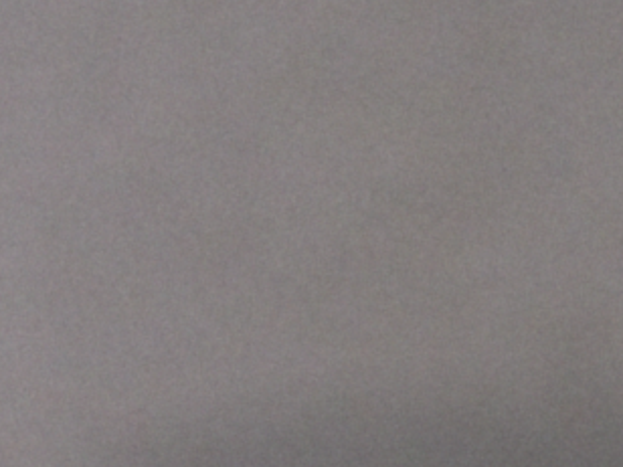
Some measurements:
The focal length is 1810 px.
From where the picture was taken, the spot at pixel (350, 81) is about 48.0 cm away.
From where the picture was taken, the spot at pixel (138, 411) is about 48.6 cm away.
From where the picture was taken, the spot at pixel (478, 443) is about 48.7 cm away.
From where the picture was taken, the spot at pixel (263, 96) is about 48.1 cm away.
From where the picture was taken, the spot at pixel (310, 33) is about 48.0 cm away.
